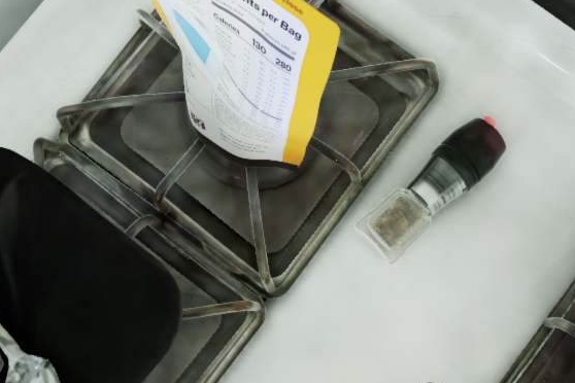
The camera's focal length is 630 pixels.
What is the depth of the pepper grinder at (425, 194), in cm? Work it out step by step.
Real span: about 12.2 cm
Edges: (370, 248), (495, 128)
Span in pixels = sqrt((495 - 370)^2 + (248 - 128)^2) = 173 px
Distance = focal length * real span / span in pixels = 630 * 12.2 / 173 = 44.4 cm
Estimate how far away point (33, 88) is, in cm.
50.0
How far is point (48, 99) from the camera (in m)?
0.503
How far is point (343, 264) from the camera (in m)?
0.478
